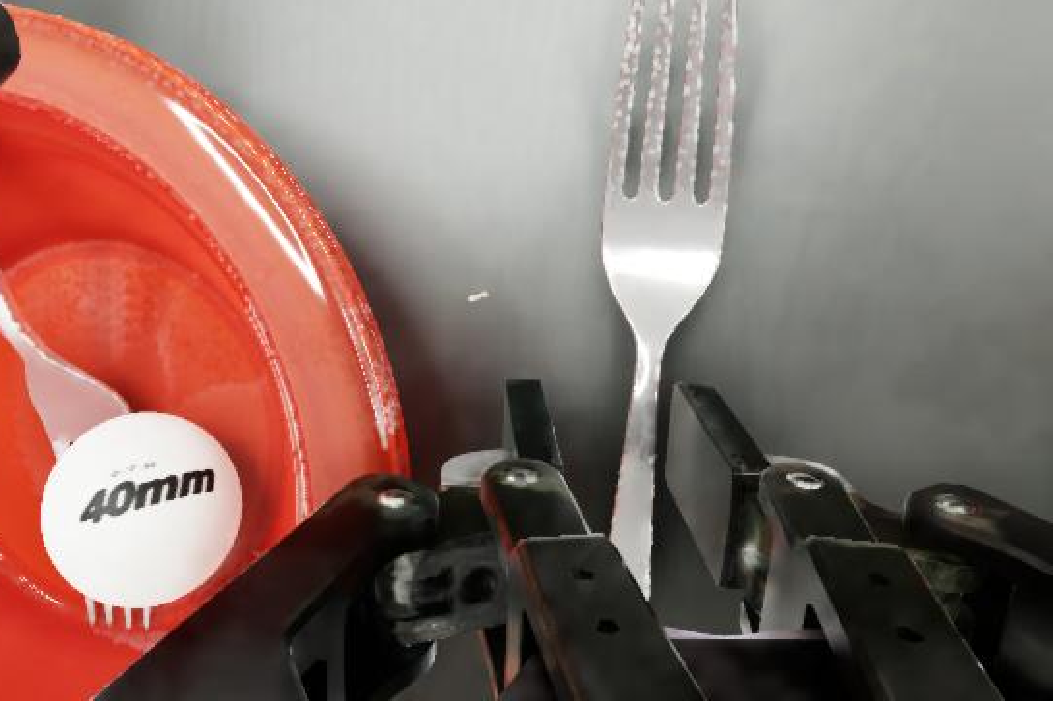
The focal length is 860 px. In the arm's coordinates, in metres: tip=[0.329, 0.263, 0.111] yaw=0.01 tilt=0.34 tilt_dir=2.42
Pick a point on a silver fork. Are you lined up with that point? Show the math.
Silver fork: at (49, 375)
Where the gripper would land: (608, 412)
Gap right in the image ~ -0.119 m
Gap up in the image ~ 0.006 m
Image right, in the arm's axes = (cos(yaw), sin(yaw)) = (cos(0.01), sin(0.01)) = (1.000, 0.010)
Image up, in the arm's axes = (-sin(yaw), cos(yaw)) = (-0.010, 1.000)
Move = gap right * image right + gap up * image up = -0.119 * (1.000, 0.010) + 0.006 * (-0.010, 1.000) = (-0.119, 0.005) m
Goal = tip + move = (0.329, 0.263) + (-0.119, 0.005) = (0.210, 0.268) m
Distance to move = sqrt((-0.119)**2 + 0.005**2) = 0.119 m
Lined up (within 0.02 m)? 0.119 >= 0.02, so no
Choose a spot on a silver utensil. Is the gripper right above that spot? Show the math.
Silver utensil: at (646, 252)
Where the gripper would land: (608, 412)
Gap right in the image ~ 0.006 m
Gap up in the image ~ 0.035 m
Image right, in the arm's axes = (cos(yaw), sin(yaw)) = (cos(0.01), sin(0.01)) = (1.000, 0.010)
Image up, in the arm's axes = (-sin(yaw), cos(yaw)) = (-0.010, 1.000)
Move = gap right * image right + gap up * image up = 0.006 * (1.000, 0.010) + 0.035 * (-0.010, 1.000) = (0.006, 0.035) m
Goal = tip + move = (0.329, 0.263) + (0.006, 0.035) = (0.335, 0.298) m
Distance to move = sqrt(0.006**2 + 0.035**2) = 0.036 m
Lined up (within 0.02 m)? 0.036 >= 0.02, so no
